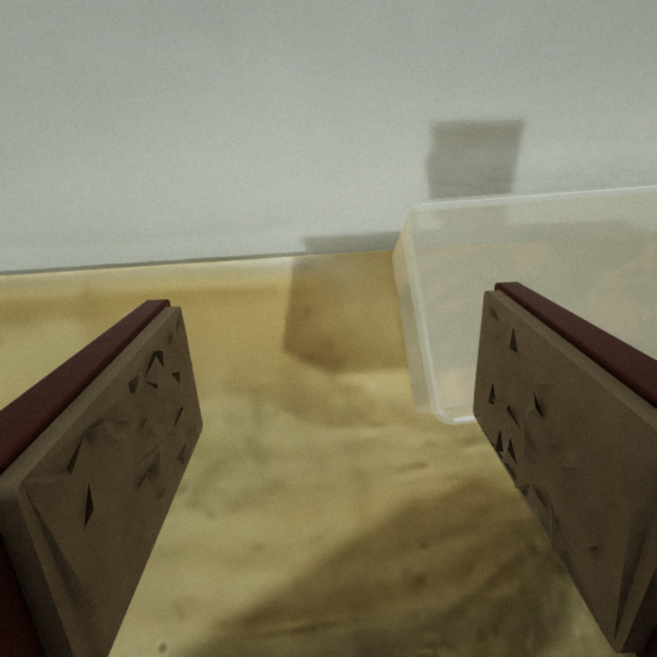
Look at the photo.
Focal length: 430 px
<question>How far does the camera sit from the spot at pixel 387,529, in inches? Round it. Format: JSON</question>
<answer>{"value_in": 7}</answer>
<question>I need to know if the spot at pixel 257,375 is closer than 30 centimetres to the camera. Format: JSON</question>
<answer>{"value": true}</answer>
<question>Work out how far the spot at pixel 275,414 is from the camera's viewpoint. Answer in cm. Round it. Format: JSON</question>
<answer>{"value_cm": 18}</answer>
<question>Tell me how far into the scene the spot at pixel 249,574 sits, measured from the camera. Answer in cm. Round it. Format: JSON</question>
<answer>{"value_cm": 16}</answer>
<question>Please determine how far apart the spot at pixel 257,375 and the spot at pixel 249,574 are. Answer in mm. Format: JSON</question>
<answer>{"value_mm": 75}</answer>
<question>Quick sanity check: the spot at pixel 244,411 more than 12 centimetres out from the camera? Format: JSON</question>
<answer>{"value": true}</answer>
